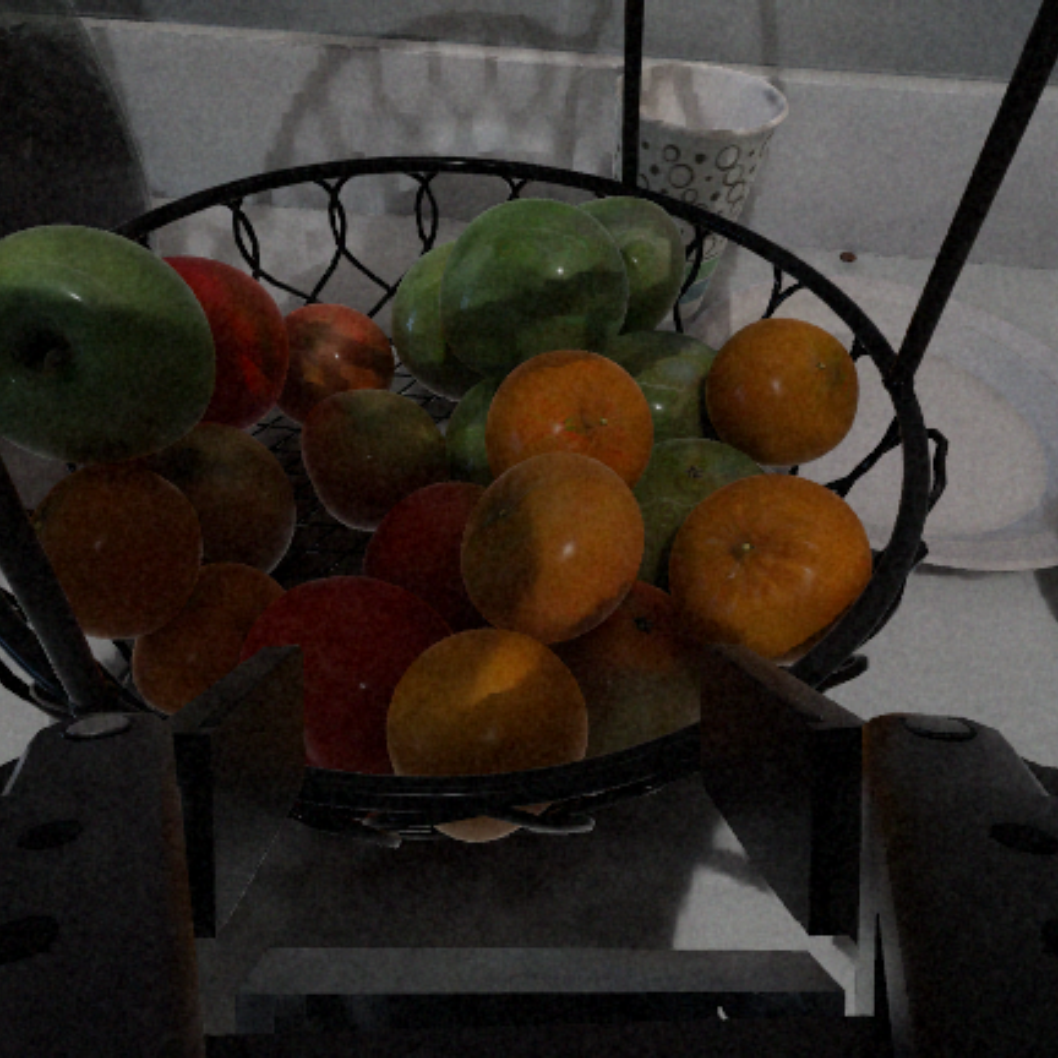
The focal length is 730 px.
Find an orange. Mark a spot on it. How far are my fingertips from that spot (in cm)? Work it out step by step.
Where the fingertips would meet: pixel (502, 704), depth ≈ 11.4 cm
Orange: pixel (564, 559), depth ≈ 17.9 cm
Forward = object depth - fingertip depth = 17.9 - 11.4 = 6.5 cm
Right of the fingertips ≈ 1.7 cm
Down from the fingertips ≈ -2.0 cm
Straight-line distance = √(forward² + right² + down²) = √(6.5² + 1.7² + (-2.0)²) = 7.0 cm
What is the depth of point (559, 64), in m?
0.433
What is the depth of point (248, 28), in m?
0.446
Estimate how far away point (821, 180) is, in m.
0.468
